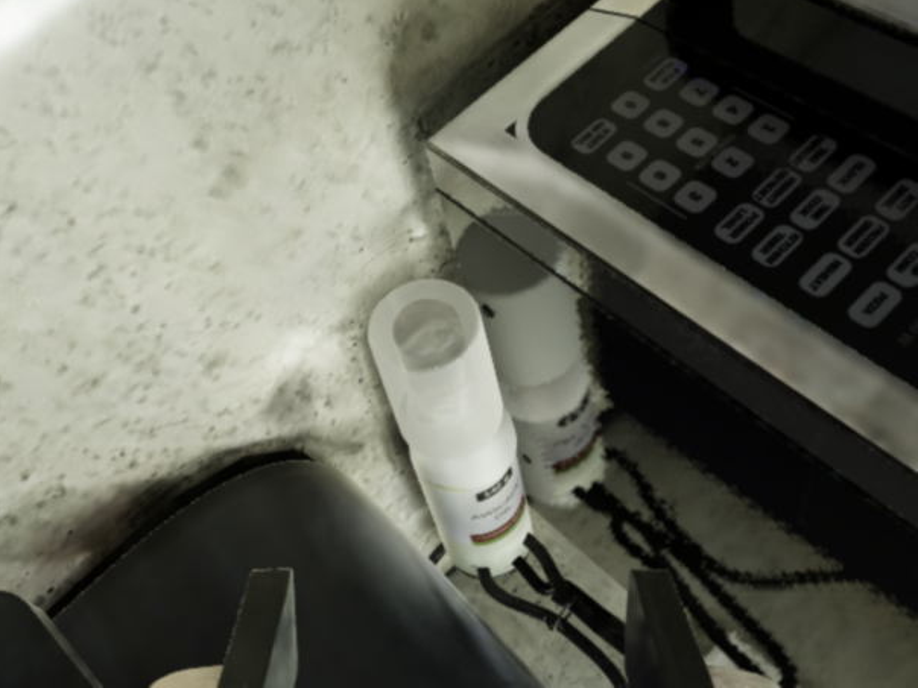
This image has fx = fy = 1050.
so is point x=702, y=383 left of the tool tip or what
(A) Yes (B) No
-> B
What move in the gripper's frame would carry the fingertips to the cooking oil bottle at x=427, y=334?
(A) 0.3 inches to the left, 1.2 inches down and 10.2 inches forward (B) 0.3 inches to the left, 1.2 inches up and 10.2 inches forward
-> A
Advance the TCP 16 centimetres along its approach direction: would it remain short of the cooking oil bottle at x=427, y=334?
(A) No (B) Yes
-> B
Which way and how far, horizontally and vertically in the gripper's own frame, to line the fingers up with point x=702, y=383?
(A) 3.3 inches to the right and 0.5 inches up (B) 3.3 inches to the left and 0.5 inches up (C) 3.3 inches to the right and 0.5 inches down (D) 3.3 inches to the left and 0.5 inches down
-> C
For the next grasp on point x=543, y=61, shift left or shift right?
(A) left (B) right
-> B
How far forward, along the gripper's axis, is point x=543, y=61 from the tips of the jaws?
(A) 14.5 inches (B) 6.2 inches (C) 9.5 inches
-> C
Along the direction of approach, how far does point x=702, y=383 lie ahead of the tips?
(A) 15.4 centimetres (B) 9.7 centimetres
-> A
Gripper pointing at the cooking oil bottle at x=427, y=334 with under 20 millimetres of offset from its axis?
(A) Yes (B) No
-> B
